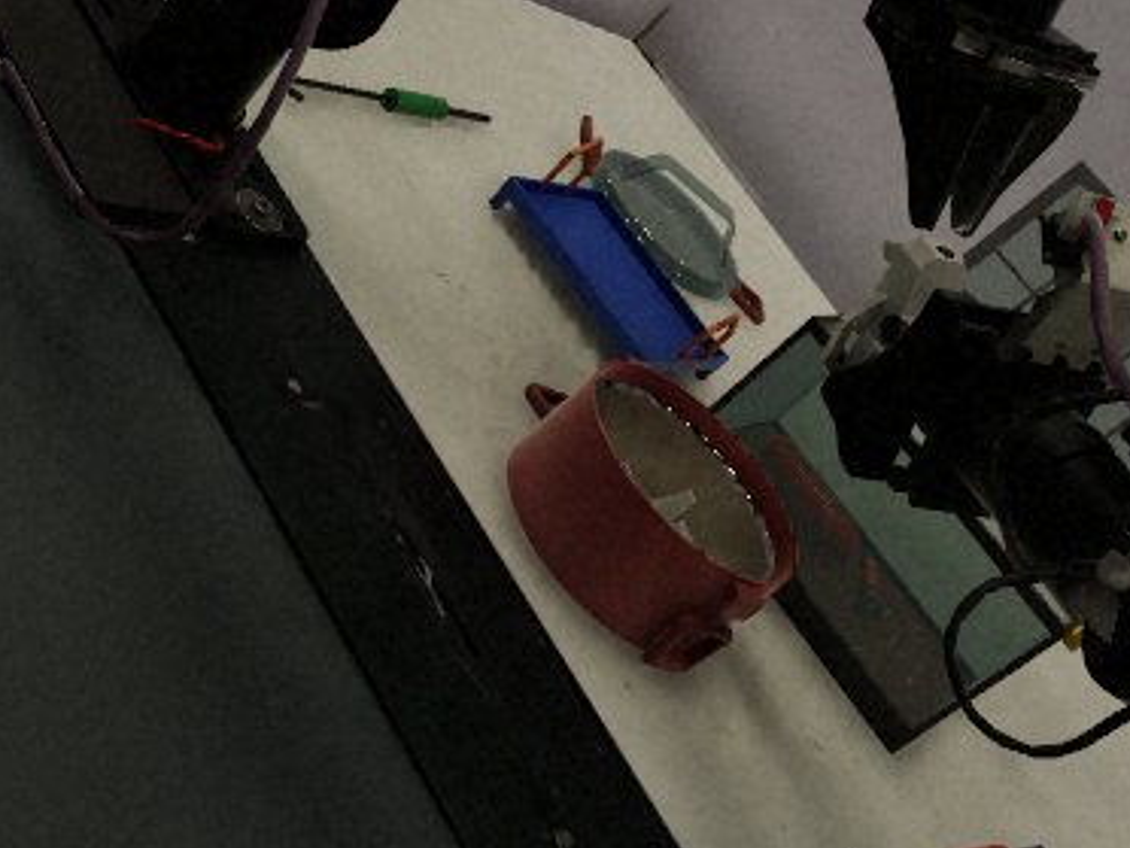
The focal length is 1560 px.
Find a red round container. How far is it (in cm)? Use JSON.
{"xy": [645, 420], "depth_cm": 86.2}
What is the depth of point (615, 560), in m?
0.755
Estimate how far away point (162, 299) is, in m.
0.702
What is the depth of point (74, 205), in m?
0.693
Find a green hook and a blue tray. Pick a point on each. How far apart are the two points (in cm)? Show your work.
Green hook: at (399, 101), depth ≈ 100.4 cm
Blue tray: at (569, 223), depth ≈ 105.2 cm
Difference in the image plane ≈ 13.3 cm
Depth difference = 105.2 − 100.4 = 4.8 cm
Straight-line distance = √(difference in the image plane² + depth difference²) = √(13.3² + 4.8²) = 14.1 cm
